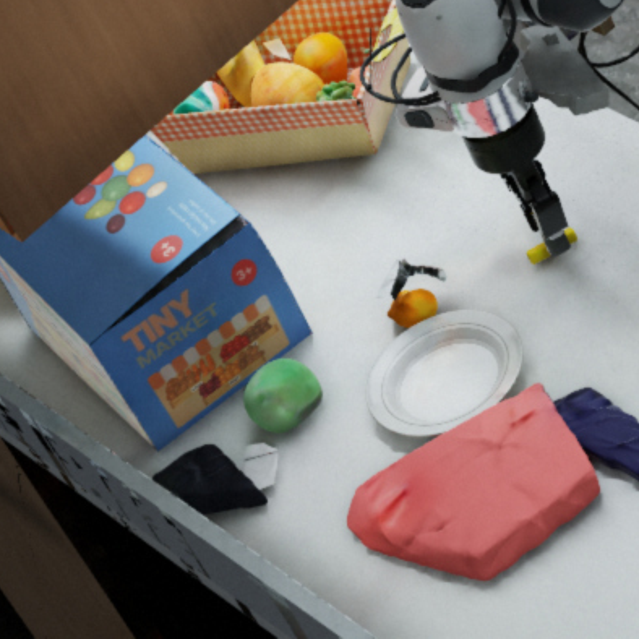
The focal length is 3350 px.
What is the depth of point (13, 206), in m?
2.77
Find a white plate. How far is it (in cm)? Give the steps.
Pixel: (448, 347)
Edge pixels: (369, 412), (515, 330)
Apparent span = sqrt((515 - 369)^2 + (412 - 330)^2) = 167 px
Real span: about 16.0 cm
Depth = focal length * real span / apparent span = 3350 * 16.0 / 167 = 321.0 cm
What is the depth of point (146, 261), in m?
3.23
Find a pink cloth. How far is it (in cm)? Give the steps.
Pixel: (516, 501)
Edge pixels: (387, 554), (577, 437)
Apparent span = sqrt((577 - 387)^2 + (554 - 437)^2) = 223 px
Real span: about 20.5 cm
Depth = focal length * real span / apparent span = 3350 * 20.5 / 223 = 308.0 cm
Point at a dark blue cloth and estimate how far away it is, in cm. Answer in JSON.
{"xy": [605, 427], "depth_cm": 306.8}
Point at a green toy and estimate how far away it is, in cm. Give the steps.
Pixel: (274, 404)
Edge pixels: (254, 422), (308, 368)
Apparent span = sqrt((308 - 254)^2 + (422 - 368)^2) = 76 px
Real span: about 7.5 cm
Depth = focal length * real span / apparent span = 3350 * 7.5 / 76 = 330.6 cm
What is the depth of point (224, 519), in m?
3.20
